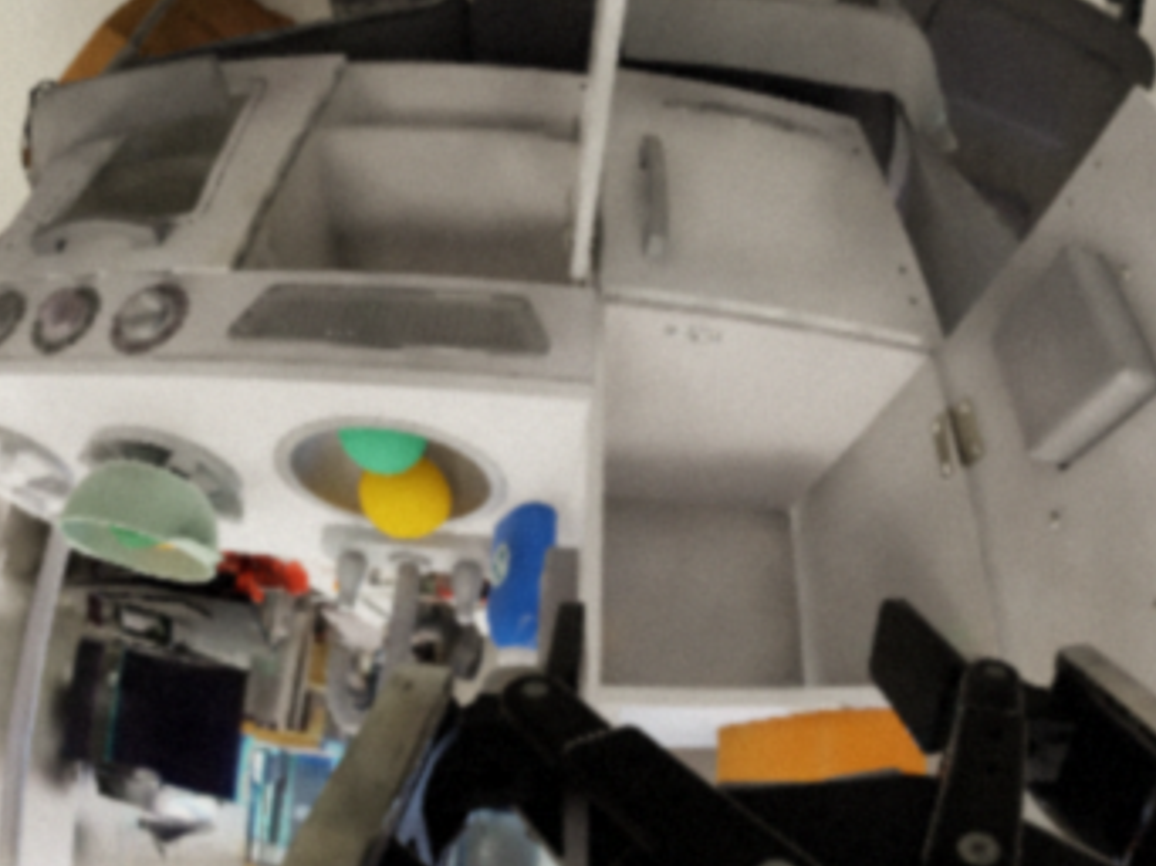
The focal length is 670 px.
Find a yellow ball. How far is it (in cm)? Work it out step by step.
Position in the image: (424, 509)
Opposite edges: (363, 510), (449, 490)
Size in the image = √((449 − 363)² + (510 − 490)²) = 88 px
True size ≈ 6.4 cm
Depth = focal length × true size / size in the image = 670 × 6.4 / 88 = 48.7 cm
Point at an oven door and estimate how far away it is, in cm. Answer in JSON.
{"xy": [180, 218], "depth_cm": 38.4}
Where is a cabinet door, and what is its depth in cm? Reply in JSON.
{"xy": [779, 224], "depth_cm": 44.8}
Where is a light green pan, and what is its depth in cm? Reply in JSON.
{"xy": [163, 495], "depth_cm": 34.5}
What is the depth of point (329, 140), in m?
0.465
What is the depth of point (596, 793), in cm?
8.2
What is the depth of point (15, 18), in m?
0.680
